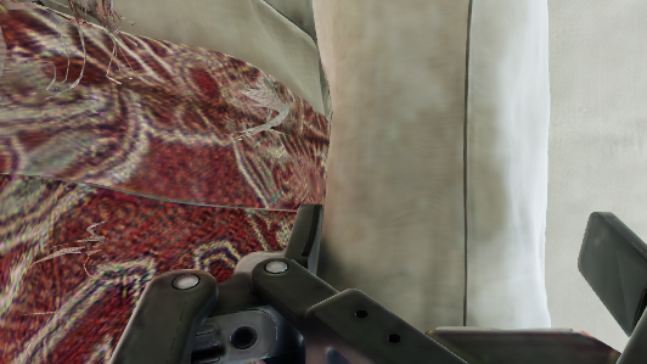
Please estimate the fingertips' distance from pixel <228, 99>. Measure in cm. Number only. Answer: 8.5
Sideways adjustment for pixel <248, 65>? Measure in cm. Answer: 7.4 left
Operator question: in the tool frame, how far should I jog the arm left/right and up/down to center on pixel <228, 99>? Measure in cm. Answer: 7.5 left, 3.7 up
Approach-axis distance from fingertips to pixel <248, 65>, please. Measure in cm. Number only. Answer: 5.1
